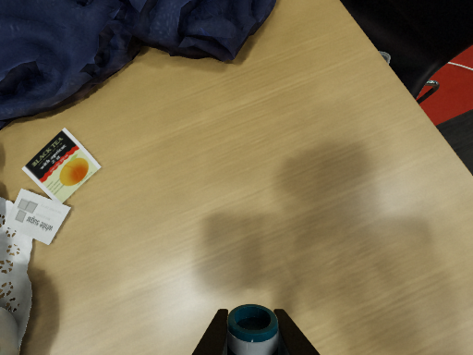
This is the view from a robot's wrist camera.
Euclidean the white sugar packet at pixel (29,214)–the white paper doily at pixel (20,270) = 5.1 cm
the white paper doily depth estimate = 19.7 cm
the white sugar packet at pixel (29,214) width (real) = 3.8 cm
